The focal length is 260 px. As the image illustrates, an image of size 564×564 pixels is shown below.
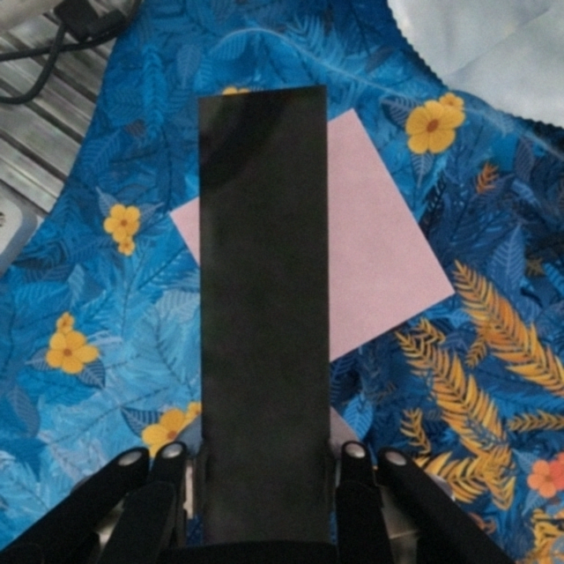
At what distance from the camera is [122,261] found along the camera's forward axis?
0.801ft

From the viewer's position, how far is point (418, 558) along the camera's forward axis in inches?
2.48

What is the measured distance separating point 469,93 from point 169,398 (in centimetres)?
40.6

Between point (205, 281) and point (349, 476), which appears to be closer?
point (349, 476)

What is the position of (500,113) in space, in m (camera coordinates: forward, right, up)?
(0.240, 0.206, 0.159)

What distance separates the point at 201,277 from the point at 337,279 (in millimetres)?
105

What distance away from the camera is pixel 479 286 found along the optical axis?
24.6cm

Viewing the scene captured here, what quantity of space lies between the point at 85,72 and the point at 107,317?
9.32 inches

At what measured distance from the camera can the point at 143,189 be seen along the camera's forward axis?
246mm

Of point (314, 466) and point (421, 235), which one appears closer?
point (314, 466)

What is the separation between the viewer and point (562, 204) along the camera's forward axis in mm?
243

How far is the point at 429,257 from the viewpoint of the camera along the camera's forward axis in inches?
6.84

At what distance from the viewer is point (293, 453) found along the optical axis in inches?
3.72

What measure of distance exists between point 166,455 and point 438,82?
1.128ft

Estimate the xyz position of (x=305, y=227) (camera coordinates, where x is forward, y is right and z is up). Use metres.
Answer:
(0.093, 0.008, 0.020)

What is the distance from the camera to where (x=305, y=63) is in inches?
9.11

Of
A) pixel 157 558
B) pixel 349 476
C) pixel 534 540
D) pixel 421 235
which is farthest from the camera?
pixel 534 540

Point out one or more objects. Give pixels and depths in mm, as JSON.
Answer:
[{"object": "long black block", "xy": [284, 155], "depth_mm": 93}]
